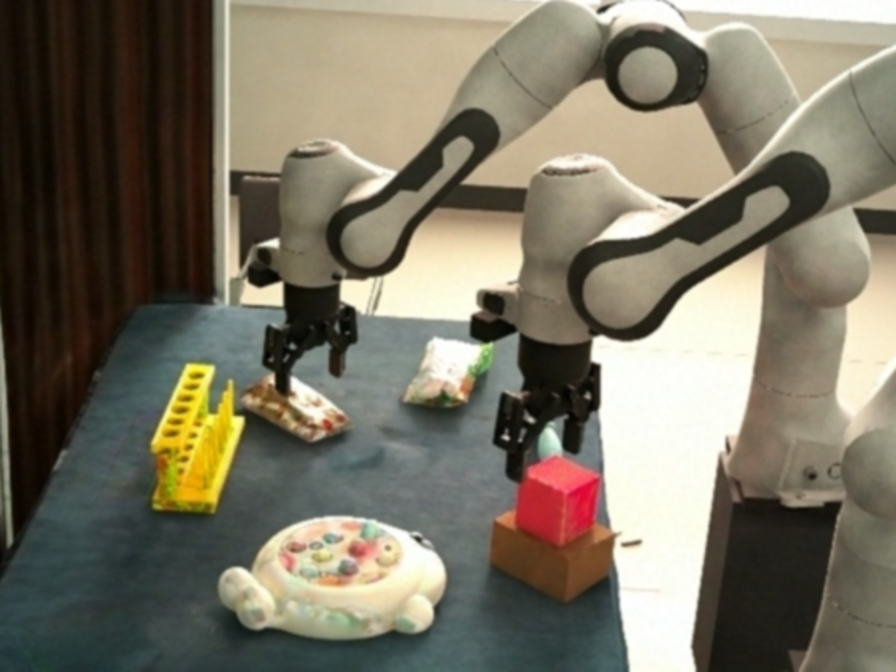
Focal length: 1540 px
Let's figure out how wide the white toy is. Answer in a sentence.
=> Side to side, the width of the white toy is about 0.8 feet.
